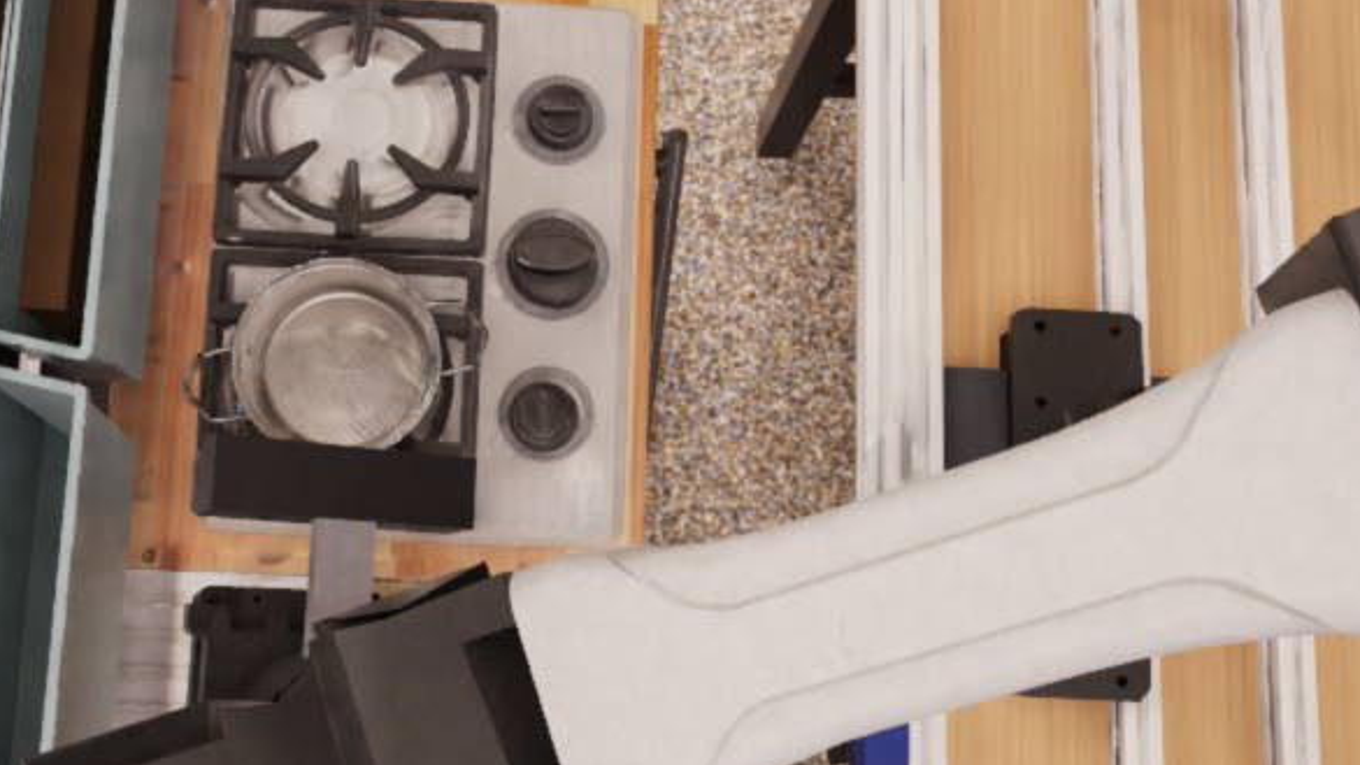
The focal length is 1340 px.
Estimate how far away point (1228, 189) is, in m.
0.74
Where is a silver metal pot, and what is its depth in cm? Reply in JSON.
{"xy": [352, 354], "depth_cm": 66.3}
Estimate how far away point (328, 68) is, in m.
0.70
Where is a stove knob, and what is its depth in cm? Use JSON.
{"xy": [542, 266], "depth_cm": 67.5}
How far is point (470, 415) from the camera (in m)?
0.67
